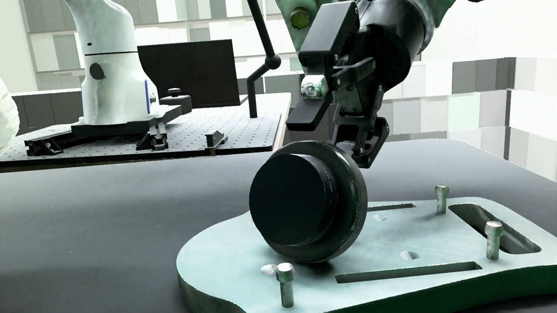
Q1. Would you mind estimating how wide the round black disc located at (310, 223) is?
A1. 8.1 centimetres.

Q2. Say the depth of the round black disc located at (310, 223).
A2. 26.3 centimetres.

